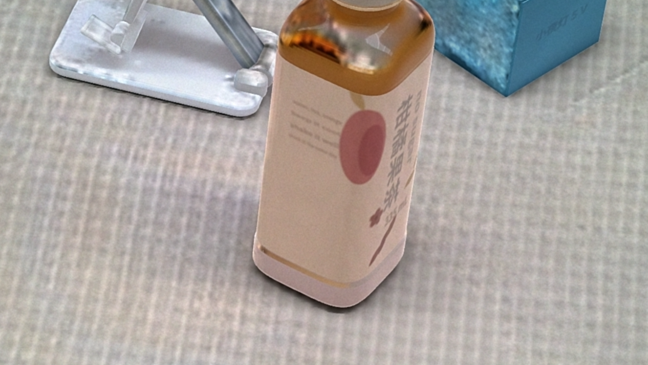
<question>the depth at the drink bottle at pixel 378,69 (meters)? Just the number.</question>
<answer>1.4</answer>
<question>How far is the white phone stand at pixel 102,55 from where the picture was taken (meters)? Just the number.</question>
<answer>1.6</answer>
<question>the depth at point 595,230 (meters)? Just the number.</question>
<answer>1.6</answer>
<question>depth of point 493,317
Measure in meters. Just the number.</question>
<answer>1.5</answer>
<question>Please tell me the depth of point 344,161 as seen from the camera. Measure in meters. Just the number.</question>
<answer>1.5</answer>
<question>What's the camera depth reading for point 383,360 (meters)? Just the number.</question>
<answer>1.5</answer>
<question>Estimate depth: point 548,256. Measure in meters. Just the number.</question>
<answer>1.6</answer>
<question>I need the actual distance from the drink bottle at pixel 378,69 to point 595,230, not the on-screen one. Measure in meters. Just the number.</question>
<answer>0.2</answer>
